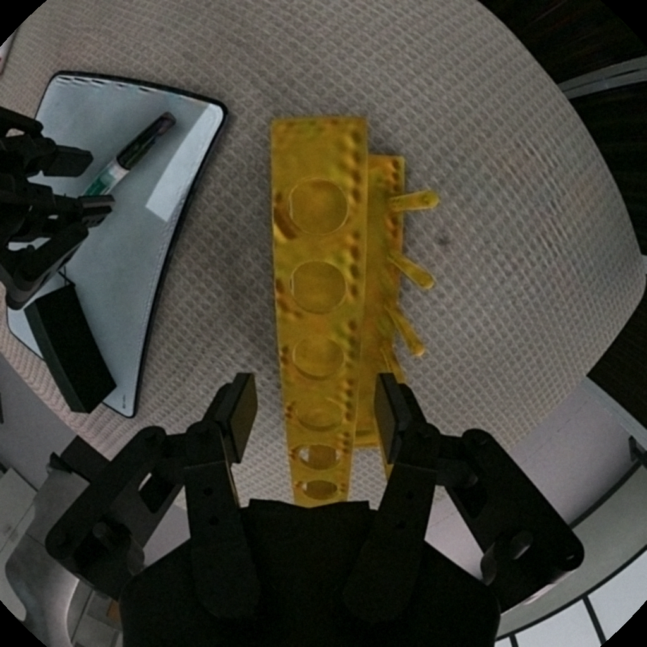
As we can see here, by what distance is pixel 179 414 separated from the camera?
0.817ft

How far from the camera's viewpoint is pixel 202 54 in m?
0.14

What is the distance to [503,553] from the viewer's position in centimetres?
4.8

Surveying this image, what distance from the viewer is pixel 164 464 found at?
80 mm

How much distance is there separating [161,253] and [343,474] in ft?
0.63

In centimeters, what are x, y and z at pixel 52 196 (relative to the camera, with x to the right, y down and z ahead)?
(-14.0, -6.5, 9.5)

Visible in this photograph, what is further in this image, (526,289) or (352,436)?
(526,289)

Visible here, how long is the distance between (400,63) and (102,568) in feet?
0.94

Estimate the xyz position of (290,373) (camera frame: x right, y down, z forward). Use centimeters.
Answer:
(-1.5, 2.2, 13.0)

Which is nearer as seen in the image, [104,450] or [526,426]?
[526,426]

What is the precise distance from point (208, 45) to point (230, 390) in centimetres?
23.7

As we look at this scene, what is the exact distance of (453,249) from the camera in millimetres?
193

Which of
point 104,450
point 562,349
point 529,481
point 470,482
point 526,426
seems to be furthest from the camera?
point 104,450

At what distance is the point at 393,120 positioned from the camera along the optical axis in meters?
0.16

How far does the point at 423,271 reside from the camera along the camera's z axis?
0.12 metres

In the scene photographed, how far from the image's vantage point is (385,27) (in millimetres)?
131

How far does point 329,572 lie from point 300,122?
0.14m
